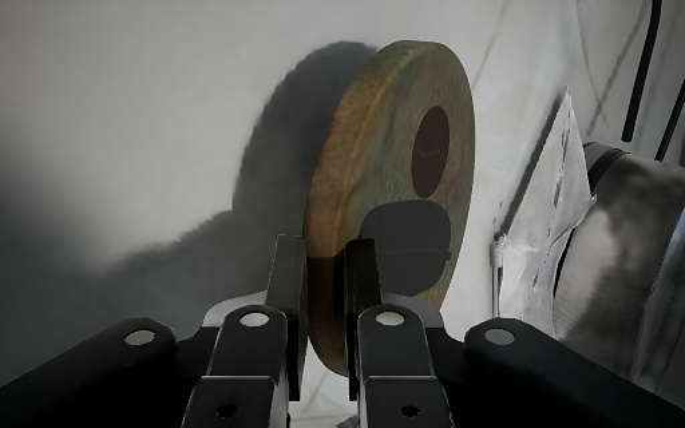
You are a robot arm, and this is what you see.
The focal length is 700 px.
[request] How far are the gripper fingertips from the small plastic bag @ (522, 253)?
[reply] Something like 21.5 cm.
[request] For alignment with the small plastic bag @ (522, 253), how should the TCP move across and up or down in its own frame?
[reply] Go 9.7 cm to the right and 8.0 cm down.
